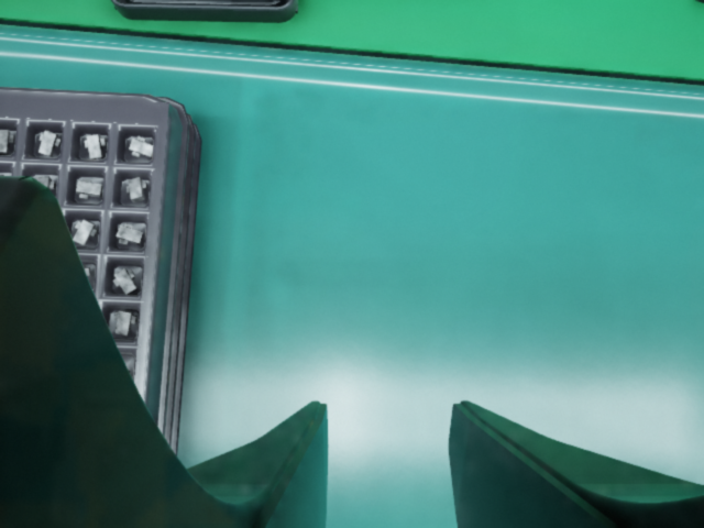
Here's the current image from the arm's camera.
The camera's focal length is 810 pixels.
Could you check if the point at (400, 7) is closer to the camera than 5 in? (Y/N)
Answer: N
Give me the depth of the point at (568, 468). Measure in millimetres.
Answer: It's 78 mm away.
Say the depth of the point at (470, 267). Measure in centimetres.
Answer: Roughly 28.5 cm.
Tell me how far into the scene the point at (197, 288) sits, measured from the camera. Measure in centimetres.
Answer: 28.4 cm, roughly.
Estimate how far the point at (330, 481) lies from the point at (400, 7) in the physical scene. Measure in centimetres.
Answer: I get 17.9 cm.
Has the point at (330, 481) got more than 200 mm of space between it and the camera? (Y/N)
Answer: Y
